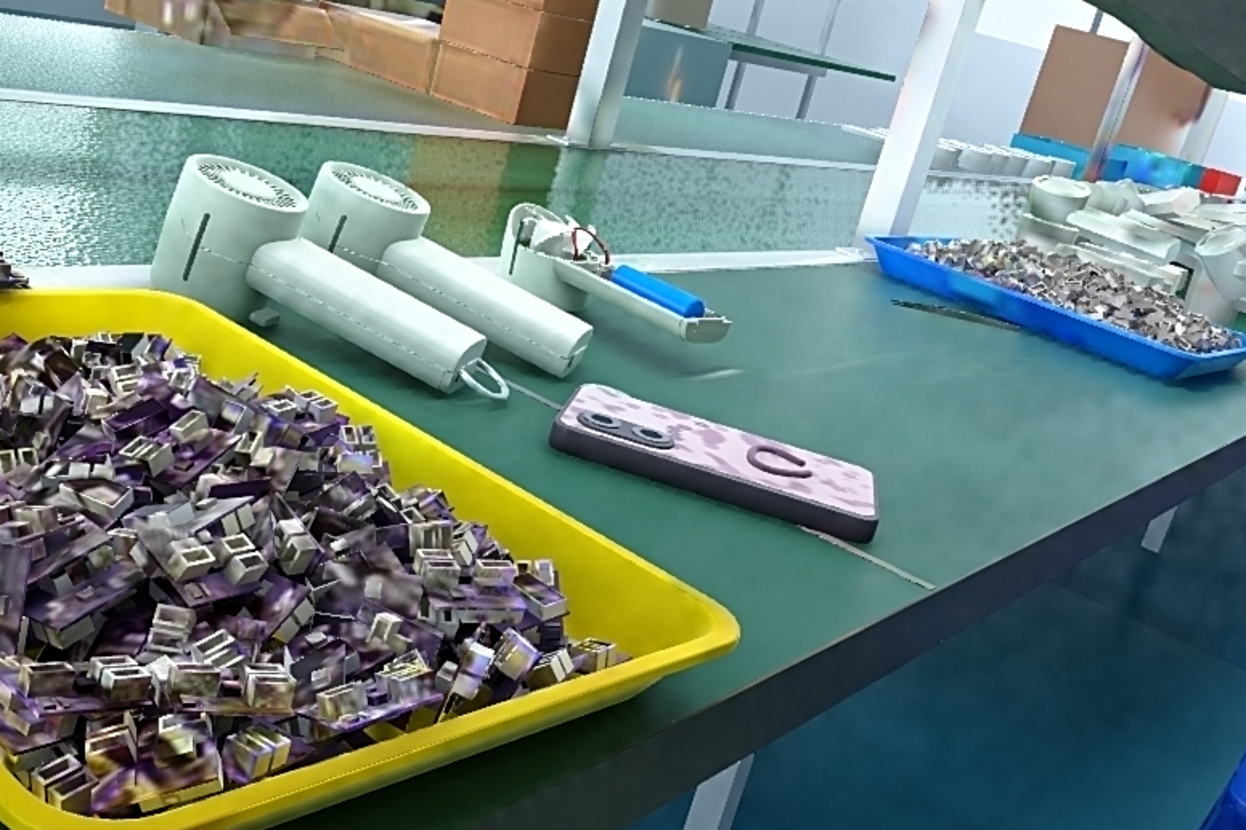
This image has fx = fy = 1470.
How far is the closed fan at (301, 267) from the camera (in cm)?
72.2
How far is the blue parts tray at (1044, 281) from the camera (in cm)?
142.4
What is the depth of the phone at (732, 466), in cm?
68.0
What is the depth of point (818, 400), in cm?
89.8
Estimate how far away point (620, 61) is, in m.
1.738
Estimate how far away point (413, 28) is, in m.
1.941
